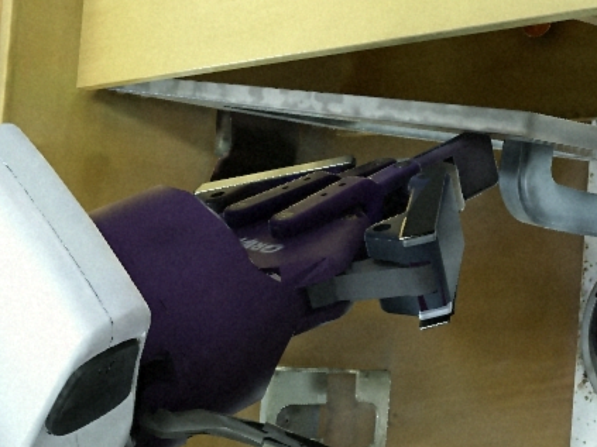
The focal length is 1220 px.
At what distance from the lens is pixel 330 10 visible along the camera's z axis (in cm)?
48.3

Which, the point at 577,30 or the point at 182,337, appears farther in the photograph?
the point at 577,30

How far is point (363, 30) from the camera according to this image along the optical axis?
0.465m

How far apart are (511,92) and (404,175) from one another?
0.810 feet

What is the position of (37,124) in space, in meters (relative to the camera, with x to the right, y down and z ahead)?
(-0.135, -0.051, 0.645)

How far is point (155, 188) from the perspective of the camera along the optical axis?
0.378 meters

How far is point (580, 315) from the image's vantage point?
90.1cm

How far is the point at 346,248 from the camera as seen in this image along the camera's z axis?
0.374 metres

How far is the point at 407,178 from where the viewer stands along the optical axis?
1.363 ft

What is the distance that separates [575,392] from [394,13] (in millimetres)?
522

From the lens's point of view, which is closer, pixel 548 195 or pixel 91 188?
pixel 548 195

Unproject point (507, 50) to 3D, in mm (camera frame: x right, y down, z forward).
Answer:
(112, -93, 648)

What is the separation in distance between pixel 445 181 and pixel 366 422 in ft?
1.339

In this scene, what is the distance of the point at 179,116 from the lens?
69.5cm

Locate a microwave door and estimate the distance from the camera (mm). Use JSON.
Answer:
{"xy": [569, 206], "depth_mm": 467}

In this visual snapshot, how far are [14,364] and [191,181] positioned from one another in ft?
1.357

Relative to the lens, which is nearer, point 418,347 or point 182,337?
point 182,337

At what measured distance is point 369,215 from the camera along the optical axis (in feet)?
1.326
